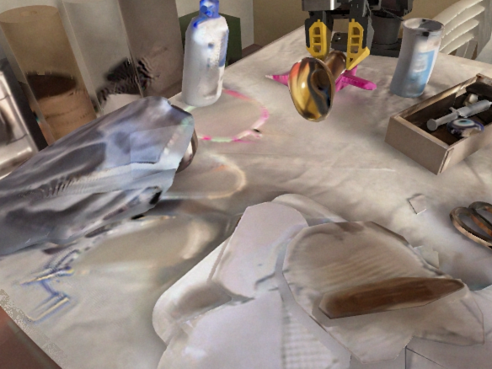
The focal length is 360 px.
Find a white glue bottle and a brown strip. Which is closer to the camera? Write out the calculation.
White glue bottle: at (203, 56), depth ≈ 52.5 cm
Brown strip: at (409, 294), depth ≈ 30.4 cm
Depths: 30.4 < 52.5
Closer: brown strip
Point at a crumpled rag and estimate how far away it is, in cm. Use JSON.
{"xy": [58, 196], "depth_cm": 38.1}
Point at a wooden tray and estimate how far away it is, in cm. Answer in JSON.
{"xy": [426, 150], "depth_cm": 45.0}
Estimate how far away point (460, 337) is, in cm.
28.1
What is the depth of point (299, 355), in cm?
27.3
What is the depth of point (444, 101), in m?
0.53
